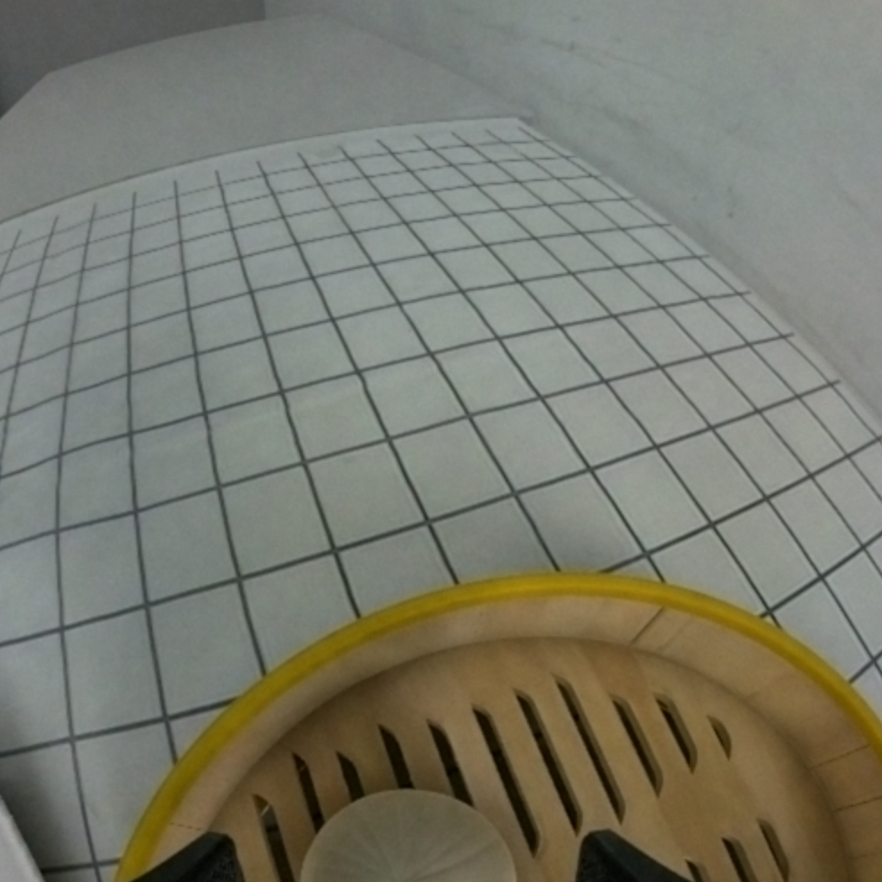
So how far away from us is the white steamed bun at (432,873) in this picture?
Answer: Approximately 10.2 centimetres.
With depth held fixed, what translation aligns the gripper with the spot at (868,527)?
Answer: Right by 23.7 centimetres, then up by 5.3 centimetres.
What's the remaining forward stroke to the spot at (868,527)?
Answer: Approximately 13.6 centimetres.
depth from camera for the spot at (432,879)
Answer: Approximately 10.1 centimetres.
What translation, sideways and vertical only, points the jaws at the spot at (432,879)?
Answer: Right by 0.6 centimetres, then down by 0.9 centimetres.
